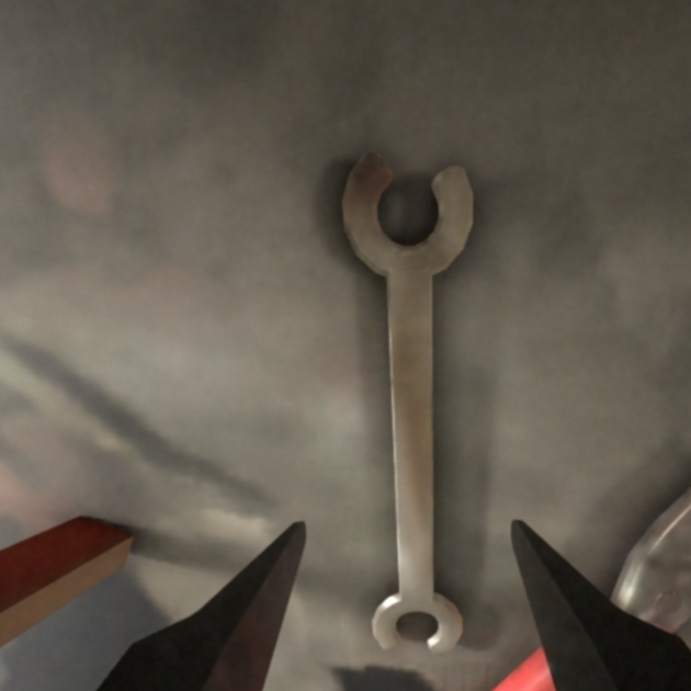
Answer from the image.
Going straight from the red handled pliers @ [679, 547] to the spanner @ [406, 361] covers 11.5 cm.
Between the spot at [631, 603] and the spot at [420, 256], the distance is 14.4 cm.
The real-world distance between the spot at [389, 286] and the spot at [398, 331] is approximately 1.3 cm.
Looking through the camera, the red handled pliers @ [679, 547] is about 8.3 cm away.
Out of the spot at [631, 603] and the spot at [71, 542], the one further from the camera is the spot at [71, 542].
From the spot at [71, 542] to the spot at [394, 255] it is 14.7 cm.
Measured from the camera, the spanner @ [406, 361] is 10.3 cm away.
